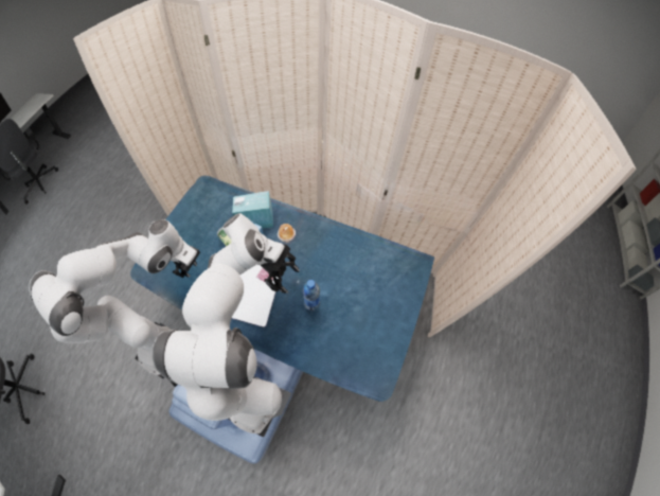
Next: point x=422, y=247 or the clear bottle at x=313, y=304, which is closer to the camera?

the clear bottle at x=313, y=304

Next: point x=418, y=467 or point x=153, y=206, which is closer to the camera?

point x=418, y=467

Next: point x=83, y=338 or point x=432, y=32, which is closer to the camera?

point x=83, y=338

Next: point x=148, y=180 or point x=576, y=180, which is closer to the camera?

point x=576, y=180

What's the straight distance from point x=153, y=206 over to the clear bottle at x=313, y=304?

2.07 m

